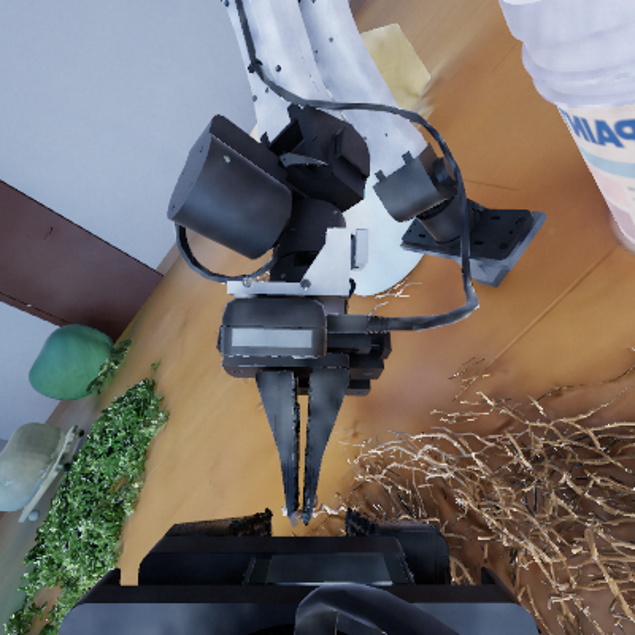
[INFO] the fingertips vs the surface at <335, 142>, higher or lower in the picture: lower
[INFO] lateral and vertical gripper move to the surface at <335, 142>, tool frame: right by 17 mm; up by 244 mm
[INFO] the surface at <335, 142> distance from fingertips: 251 mm
